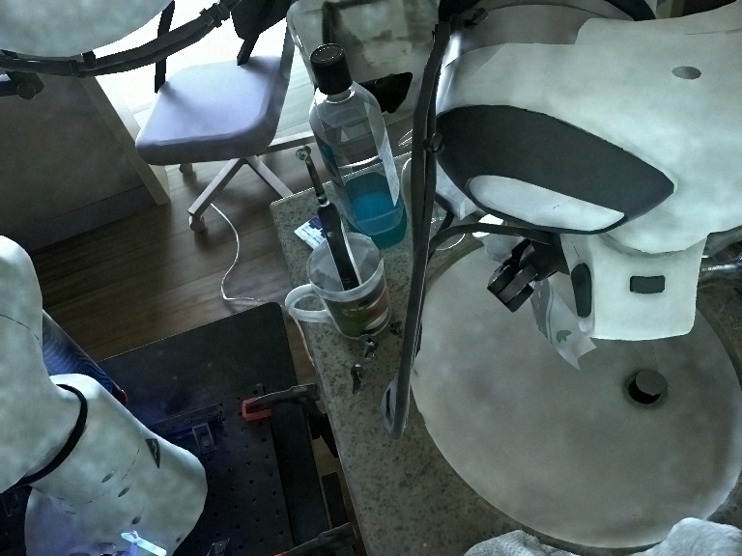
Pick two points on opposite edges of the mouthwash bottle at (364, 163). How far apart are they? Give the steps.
Physical size ≈ 8.5 cm
Edge pixels: (329, 175), (392, 154)
Size in pixels = √((392 − 329)² + (175 − 154)²) = 66 px
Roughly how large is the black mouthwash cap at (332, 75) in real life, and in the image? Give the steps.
Physical size ≈ 5.6 cm
Edge pixels: (324, 45), (338, 93)
Size in pixels = √((338 − 324)² + (93 − 45)²) = 50 px
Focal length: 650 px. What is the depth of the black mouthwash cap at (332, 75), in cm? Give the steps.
Depth = focal length × physical size / size in pixels = 650 × 5.6 / 50 = 72.8 cm
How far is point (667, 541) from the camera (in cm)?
56.7
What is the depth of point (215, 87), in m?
2.082
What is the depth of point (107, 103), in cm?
207.4
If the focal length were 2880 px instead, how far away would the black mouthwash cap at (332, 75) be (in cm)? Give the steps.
Depth = focal length × physical size / size in pixels = 2880 × 5.6 / 50 = 322.6 cm
